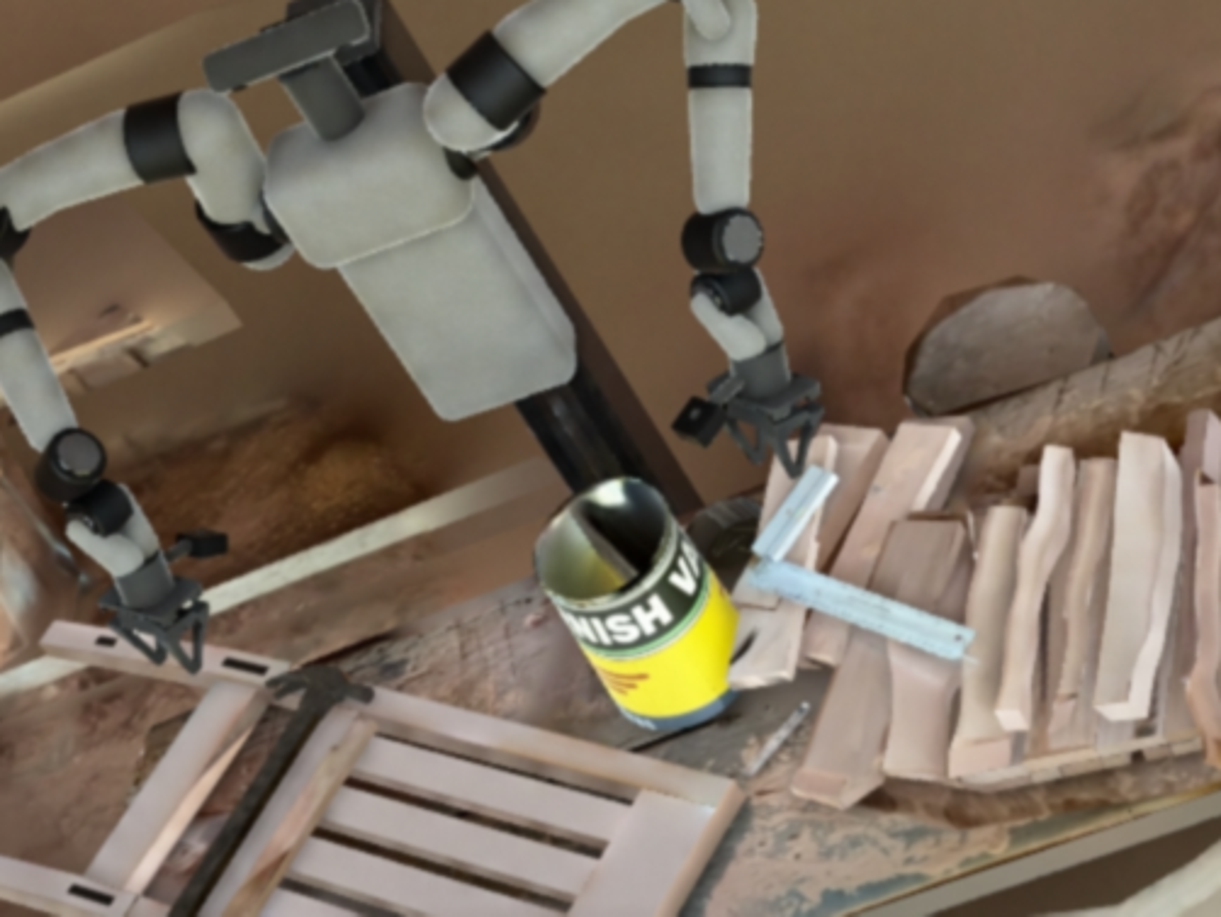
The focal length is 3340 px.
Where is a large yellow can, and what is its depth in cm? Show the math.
Location: (628, 570)
Edge pixels: (572, 494), (714, 714)
Span in the image = sqrt((714 - 572)^2 + (714 - 494)^2) = 262 px
Actual span: about 26.6 cm
Distance from the camera = focal length * actual span / span in the image = 3340 * 26.6 / 262 = 339.1 cm
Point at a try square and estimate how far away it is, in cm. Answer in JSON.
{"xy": [769, 546], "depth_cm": 341.3}
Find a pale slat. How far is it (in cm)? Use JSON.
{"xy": [1034, 553], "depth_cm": 324.2}
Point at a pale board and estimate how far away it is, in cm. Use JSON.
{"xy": [774, 655], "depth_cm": 332.9}
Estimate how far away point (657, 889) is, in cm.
324.4
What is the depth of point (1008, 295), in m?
3.86
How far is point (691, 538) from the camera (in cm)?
354.0
